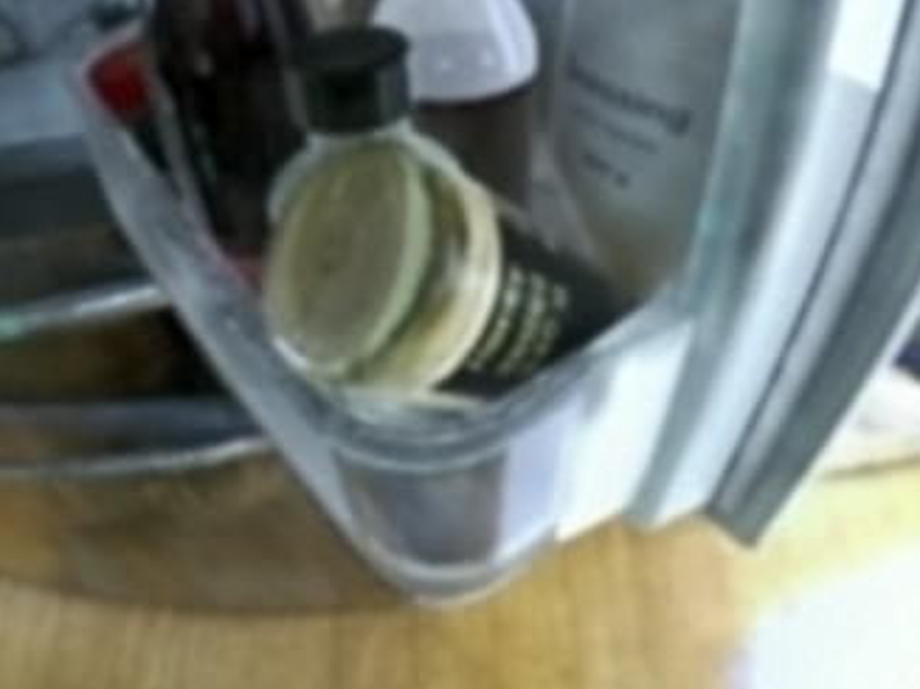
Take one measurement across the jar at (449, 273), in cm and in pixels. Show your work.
Physical size: about 5.4 cm
Edges: (375, 396), (497, 197)
Size in pixels = sqrt((497 - 375)^2 + (396 - 197)^2) = 233 px
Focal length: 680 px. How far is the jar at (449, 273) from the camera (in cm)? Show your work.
Distance = focal length * physical size / size in pixels = 680 * 5.4 / 233 = 15.8 cm
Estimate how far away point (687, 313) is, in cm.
16.9
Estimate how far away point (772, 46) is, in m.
0.115
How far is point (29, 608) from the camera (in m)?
1.070
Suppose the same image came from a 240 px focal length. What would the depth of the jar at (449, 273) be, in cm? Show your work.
Distance = focal length * physical size / size in pixels = 240 * 5.4 / 233 = 5.6 cm
